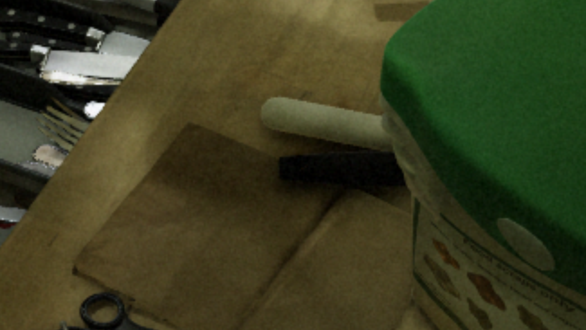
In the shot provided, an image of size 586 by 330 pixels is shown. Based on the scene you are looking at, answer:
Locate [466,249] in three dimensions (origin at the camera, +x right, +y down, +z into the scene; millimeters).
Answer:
(99, 49, 770)

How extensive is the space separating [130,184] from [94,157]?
0.038 metres

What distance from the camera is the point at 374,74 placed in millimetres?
1026

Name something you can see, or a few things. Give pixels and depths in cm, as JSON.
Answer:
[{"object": "brown paper", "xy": [294, 280], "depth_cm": 88.4}]

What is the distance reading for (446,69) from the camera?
719mm

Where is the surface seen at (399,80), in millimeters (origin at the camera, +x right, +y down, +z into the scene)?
(59, -47, 732)

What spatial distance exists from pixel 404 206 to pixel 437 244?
14.1 centimetres

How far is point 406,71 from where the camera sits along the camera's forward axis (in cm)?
72.7

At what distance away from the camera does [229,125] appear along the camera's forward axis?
0.982m

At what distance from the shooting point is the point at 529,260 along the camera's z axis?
68.1cm

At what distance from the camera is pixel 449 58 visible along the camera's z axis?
0.723 meters

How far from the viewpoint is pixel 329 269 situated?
893 millimetres

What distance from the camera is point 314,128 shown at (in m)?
0.962
